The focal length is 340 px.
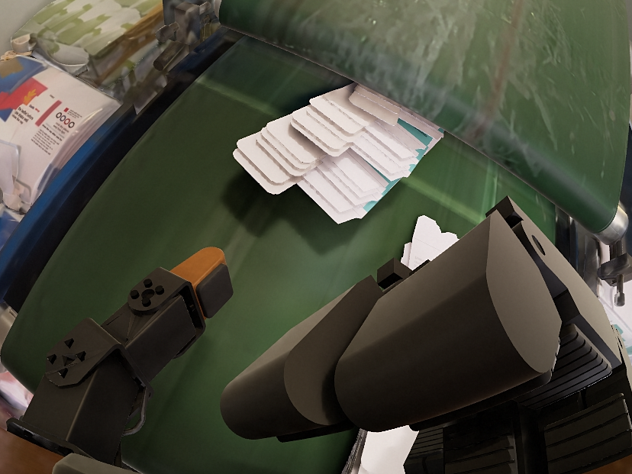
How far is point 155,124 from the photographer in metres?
0.269

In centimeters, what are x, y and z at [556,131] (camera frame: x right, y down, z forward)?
(22.7, -9.6, 25.1)

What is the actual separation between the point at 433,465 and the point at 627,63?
1.632ft

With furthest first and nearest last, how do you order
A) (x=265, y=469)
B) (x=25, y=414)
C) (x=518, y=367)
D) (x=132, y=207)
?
1. (x=132, y=207)
2. (x=265, y=469)
3. (x=25, y=414)
4. (x=518, y=367)

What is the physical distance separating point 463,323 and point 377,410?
0.015 metres

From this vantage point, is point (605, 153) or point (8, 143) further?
point (8, 143)

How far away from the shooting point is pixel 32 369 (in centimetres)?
17.4

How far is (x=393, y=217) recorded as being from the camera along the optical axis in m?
0.289

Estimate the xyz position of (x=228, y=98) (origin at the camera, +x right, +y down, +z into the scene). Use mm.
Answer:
(-84, -132, 297)

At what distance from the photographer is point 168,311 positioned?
131 mm

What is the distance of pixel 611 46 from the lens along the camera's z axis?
0.858ft

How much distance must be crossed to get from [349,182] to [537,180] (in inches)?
7.19

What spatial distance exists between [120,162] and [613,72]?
54.3 cm

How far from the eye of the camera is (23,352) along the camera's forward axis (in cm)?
17.5

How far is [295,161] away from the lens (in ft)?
0.800

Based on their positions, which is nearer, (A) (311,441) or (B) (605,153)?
(A) (311,441)

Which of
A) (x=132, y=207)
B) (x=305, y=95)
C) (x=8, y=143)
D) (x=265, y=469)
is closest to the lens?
(x=265, y=469)

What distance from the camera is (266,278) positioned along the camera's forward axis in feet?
0.801

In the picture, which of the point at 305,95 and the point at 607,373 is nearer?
the point at 607,373

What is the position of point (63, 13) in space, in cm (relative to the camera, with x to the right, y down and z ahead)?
(-69.8, -60.9, 59.9)

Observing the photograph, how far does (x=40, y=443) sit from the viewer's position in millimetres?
85

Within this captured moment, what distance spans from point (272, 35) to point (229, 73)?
0.074m

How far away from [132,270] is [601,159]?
1.454 ft
